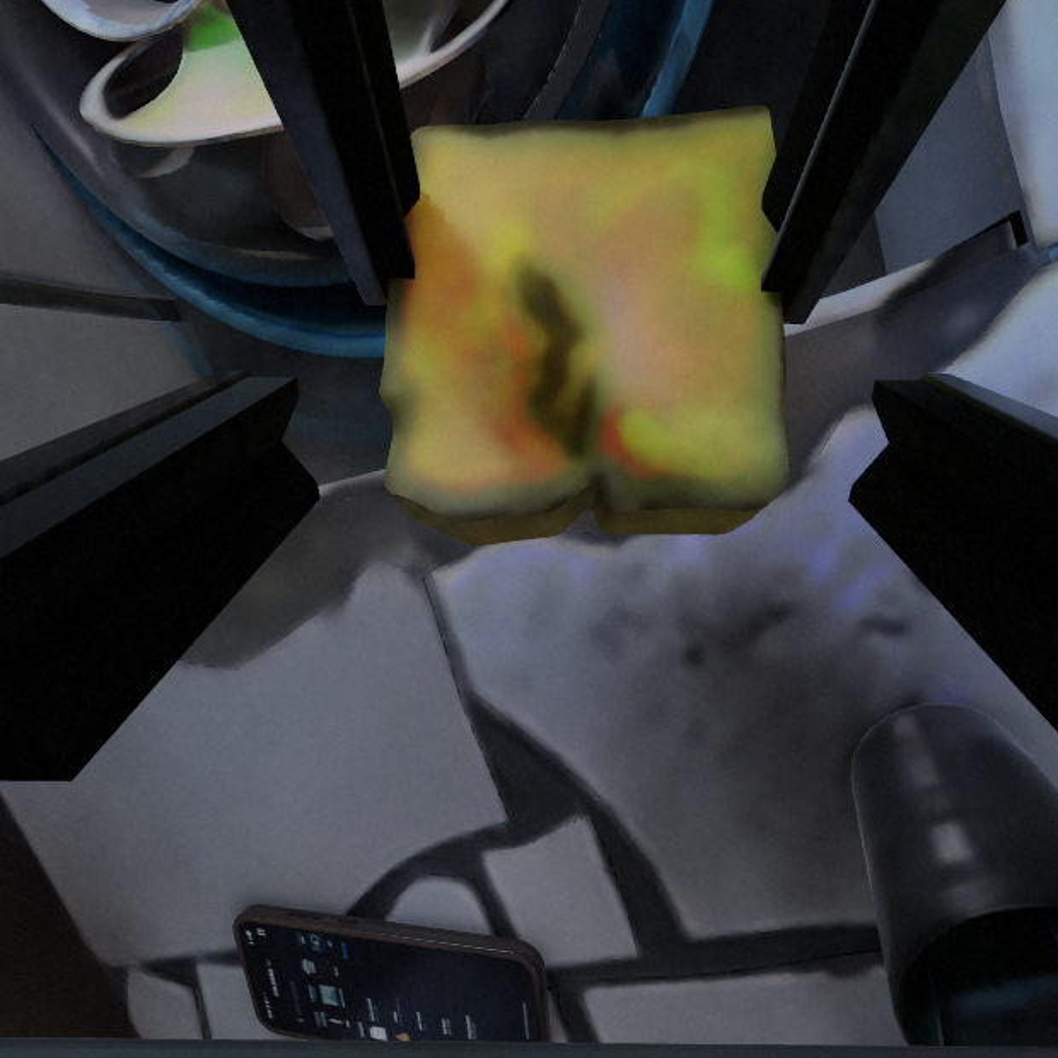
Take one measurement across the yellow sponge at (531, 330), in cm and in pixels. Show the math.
Physical span ~ 8.1 cm
Opposite edges: (385, 338), (782, 318)
Span in the image = sqrt((782 - 385)**2 + (338 - 318)**2) = 398 px
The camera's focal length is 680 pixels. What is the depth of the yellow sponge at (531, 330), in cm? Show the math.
Depth = focal length * physical span / span in the image = 680 * 8.1 / 398 = 13.8 cm
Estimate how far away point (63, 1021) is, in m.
0.400
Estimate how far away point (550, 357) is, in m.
0.139
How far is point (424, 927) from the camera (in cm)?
34.4
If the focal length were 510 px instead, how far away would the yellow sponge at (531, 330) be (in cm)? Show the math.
Depth = focal length * physical span / span in the image = 510 * 8.1 / 398 = 10.4 cm
